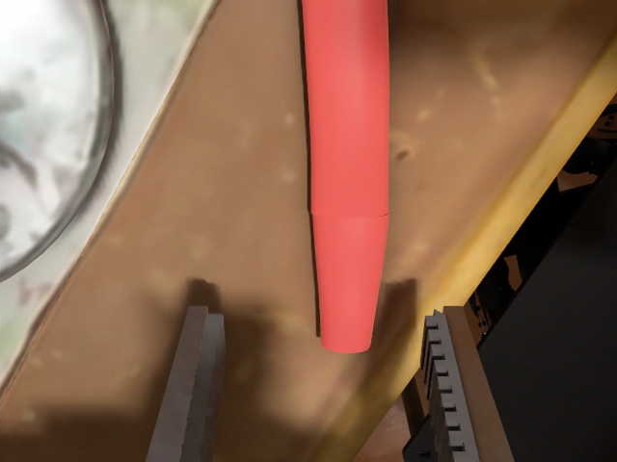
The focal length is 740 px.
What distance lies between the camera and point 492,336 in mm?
699

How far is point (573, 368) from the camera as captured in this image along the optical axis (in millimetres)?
710

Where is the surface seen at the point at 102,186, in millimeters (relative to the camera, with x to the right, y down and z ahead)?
(-45, -10, 161)

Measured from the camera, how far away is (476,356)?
0.130 metres

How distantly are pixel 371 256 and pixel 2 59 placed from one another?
0.081m

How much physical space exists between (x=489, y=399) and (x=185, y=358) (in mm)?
52

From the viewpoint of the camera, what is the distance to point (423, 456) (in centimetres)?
74.7

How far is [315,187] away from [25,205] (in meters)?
0.057

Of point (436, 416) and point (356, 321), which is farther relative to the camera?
point (356, 321)

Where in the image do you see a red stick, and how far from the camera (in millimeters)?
[350, 141], 149 millimeters

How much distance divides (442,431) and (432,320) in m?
0.024

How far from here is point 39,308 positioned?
0.171 metres

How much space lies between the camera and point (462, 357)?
0.130 metres

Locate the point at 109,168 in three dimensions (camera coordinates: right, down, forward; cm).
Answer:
(-4.3, -1.3, 16.0)

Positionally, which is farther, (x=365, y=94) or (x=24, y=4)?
(x=365, y=94)

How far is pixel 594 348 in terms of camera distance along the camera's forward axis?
0.703 m

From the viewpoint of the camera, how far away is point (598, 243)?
0.668 m
